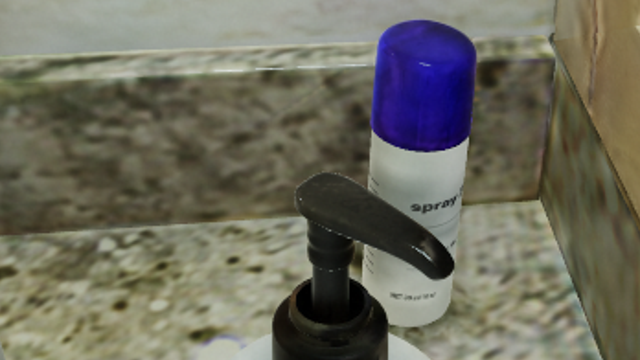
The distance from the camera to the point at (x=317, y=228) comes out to 273 mm.
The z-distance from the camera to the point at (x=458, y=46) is 449 mm.
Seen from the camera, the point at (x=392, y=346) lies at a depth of 318 mm.
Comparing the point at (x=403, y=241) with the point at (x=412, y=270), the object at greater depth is the point at (x=412, y=270).
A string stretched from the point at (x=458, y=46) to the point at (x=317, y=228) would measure 191 mm.
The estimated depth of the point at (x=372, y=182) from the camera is 478 mm.
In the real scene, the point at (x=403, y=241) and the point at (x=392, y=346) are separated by 65 mm, point to point.
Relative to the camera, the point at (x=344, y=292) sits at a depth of 286 mm.
